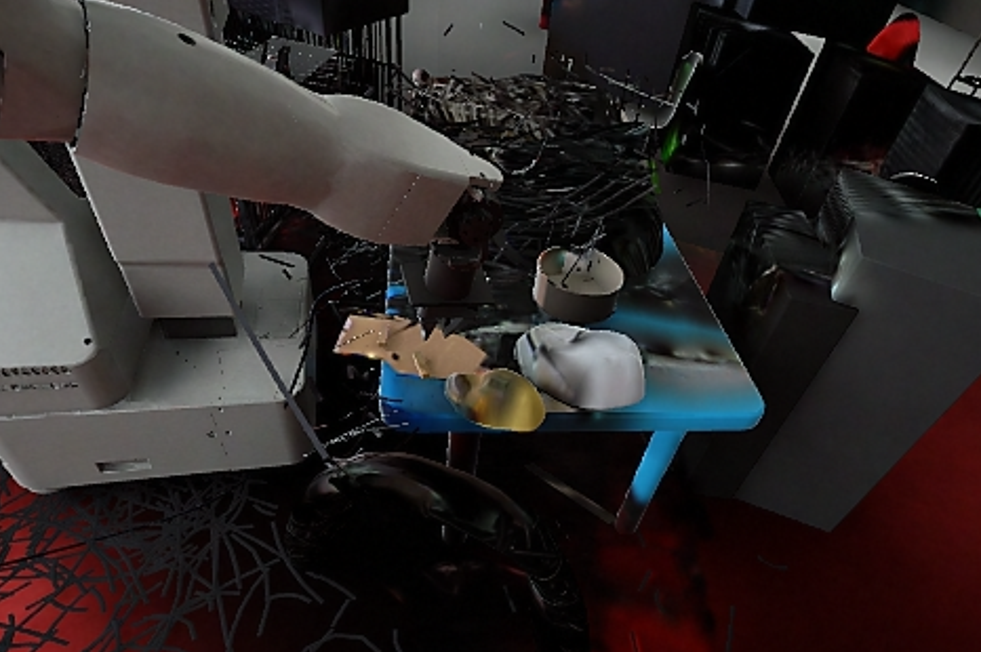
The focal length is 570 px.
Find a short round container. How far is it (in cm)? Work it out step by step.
Position in the image: (579, 306)
Endpoints: (536, 276), (618, 294)
Apparent size = √((618 - 536)² + (294 - 276)²) = 84 px
Actual size ≈ 14.2 cm
Depth = focal length × actual size / apparent size = 570 × 14.2 / 84 = 96.4 cm
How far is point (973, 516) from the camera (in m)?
1.54
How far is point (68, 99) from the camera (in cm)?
33.5
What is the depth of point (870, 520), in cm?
145.8
